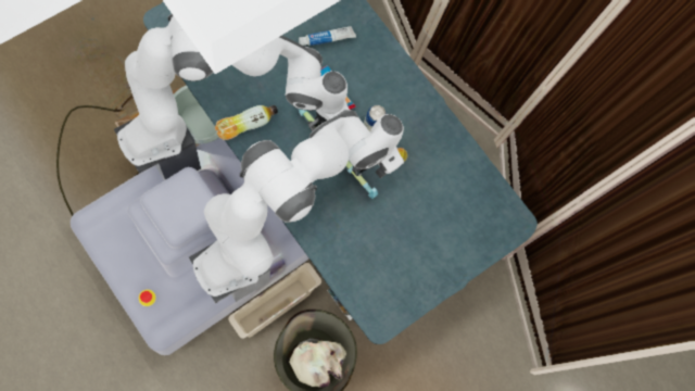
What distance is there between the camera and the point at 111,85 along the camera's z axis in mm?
3420

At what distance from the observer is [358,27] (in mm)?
2832

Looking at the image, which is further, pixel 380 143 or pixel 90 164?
pixel 90 164

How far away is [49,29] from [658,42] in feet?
8.324

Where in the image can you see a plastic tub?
(258,306)

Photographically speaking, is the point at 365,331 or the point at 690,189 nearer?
the point at 690,189

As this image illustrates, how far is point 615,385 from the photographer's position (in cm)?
330.7

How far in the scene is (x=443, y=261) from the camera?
2.636m

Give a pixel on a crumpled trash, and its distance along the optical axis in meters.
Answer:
(306, 355), 2.967 meters

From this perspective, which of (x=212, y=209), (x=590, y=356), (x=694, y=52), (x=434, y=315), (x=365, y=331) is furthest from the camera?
(x=434, y=315)

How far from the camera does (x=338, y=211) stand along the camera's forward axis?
264.3 centimetres

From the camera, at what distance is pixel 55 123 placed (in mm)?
3349

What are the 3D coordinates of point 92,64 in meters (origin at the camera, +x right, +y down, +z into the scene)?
(-1.104, -0.567, 3.436)

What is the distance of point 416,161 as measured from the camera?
2.720 metres

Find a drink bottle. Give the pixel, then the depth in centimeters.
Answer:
(238, 127), 262.1 centimeters

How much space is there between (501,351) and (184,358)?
1.296 m

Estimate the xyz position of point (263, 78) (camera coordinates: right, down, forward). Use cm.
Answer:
(-29.1, -40.4, 274.0)

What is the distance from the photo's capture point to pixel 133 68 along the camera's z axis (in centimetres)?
222.8

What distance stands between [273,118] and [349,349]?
95.8 centimetres

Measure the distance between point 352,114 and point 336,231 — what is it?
500 millimetres
